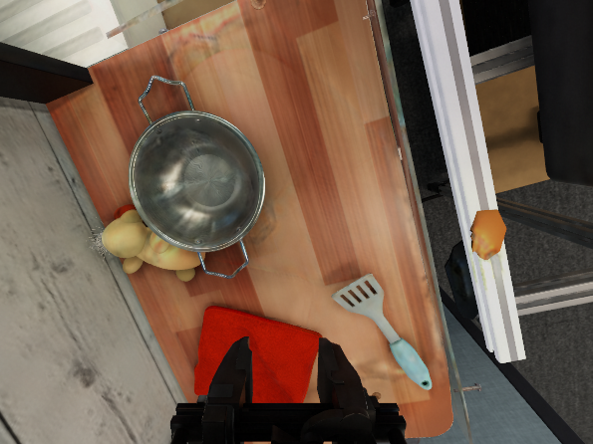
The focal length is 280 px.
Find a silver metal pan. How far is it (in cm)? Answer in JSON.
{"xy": [195, 204], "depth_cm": 22.3}
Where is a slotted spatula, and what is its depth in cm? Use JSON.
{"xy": [415, 373], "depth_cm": 22.9}
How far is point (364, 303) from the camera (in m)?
0.223
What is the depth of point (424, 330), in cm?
23.1
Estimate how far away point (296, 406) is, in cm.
12.2
